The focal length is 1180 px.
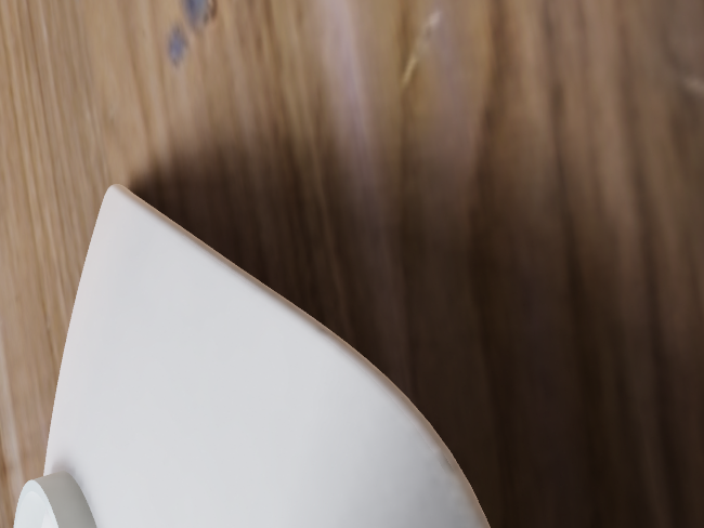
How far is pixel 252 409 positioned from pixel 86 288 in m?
0.10

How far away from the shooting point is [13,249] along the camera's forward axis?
319 millimetres

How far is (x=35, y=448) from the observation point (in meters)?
0.32

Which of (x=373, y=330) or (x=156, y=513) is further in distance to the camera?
(x=373, y=330)

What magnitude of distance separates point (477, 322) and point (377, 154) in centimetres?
3.4

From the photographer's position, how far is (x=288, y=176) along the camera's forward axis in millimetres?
216

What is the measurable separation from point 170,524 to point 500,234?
6.4 centimetres

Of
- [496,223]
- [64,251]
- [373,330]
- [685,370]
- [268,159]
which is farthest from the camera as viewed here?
[64,251]

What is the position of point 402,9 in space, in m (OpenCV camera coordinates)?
(0.008, -0.040, 0.189)

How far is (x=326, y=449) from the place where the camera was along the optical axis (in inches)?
4.98

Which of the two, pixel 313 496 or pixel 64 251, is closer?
pixel 313 496

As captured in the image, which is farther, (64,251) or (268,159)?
(64,251)

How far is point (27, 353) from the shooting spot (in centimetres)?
31.8

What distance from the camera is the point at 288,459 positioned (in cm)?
13.2

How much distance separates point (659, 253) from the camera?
0.506 feet

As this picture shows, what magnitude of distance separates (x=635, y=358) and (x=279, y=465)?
0.175ft

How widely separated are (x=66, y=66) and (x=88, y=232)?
0.132 ft

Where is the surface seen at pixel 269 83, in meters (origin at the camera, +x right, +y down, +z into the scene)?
(-0.015, -0.033, 0.219)

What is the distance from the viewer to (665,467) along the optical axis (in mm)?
156

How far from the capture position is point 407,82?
189 millimetres

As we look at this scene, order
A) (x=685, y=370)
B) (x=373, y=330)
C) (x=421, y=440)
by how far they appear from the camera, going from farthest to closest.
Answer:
(x=373, y=330) → (x=685, y=370) → (x=421, y=440)

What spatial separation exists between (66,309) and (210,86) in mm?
89

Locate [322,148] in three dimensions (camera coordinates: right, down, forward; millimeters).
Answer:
(-5, -20, 208)
